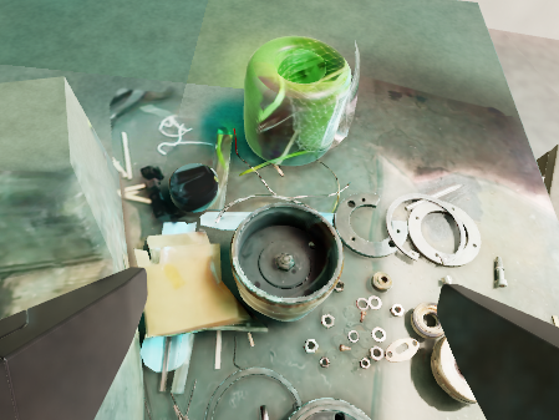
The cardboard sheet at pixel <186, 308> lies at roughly 32 cm from the camera.
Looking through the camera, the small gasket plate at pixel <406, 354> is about 35 cm away.
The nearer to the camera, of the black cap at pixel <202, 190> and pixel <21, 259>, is pixel <21, 259>.
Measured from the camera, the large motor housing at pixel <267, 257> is 34 cm away.
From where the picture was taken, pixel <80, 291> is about 8 cm away.
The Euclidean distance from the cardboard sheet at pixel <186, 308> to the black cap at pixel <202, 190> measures 13 cm.
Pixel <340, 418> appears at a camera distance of 31 cm.
